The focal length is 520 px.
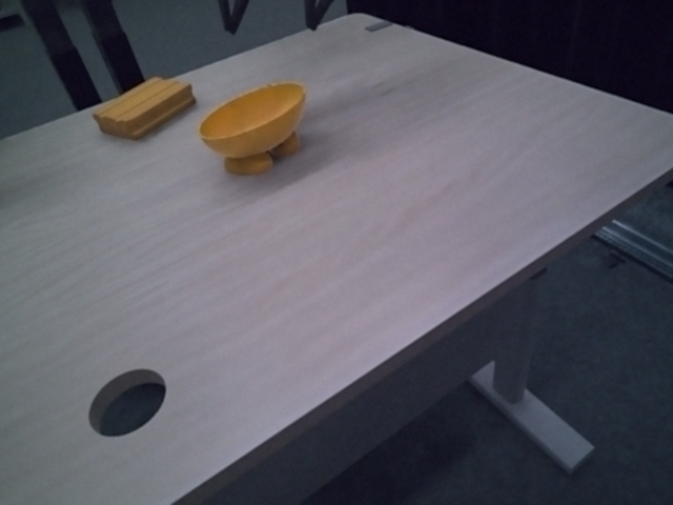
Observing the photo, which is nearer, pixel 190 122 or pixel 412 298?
pixel 412 298

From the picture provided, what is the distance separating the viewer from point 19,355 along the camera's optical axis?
391 mm

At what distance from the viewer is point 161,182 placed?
1.796 feet

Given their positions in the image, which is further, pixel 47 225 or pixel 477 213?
pixel 47 225

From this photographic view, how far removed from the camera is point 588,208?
1.373ft

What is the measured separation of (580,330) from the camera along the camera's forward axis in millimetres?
1070

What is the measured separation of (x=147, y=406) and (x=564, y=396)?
0.835 metres

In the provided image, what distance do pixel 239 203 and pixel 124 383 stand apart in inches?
7.77

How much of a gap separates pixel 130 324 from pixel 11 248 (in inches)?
7.43

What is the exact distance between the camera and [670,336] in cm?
102.8

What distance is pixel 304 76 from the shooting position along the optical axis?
2.304 feet

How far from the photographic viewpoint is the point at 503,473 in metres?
0.878

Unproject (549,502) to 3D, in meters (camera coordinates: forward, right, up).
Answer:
(0.833, 0.347, -0.406)

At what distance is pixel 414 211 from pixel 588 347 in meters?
0.771

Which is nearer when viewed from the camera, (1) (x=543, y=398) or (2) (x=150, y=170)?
(2) (x=150, y=170)

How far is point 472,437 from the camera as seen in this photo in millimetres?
935

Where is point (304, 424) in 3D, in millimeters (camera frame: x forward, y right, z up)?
(322, -20, -107)
